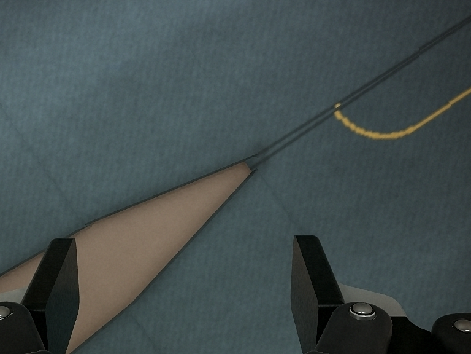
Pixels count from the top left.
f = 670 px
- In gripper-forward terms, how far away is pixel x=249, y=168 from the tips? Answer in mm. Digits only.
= 110
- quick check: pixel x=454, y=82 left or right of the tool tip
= right
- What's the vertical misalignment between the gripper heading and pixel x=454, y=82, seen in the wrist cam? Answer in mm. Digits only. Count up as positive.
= +29
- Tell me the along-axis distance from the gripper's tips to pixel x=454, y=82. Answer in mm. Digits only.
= 106
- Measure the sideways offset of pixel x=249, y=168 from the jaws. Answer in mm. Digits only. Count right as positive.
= +26
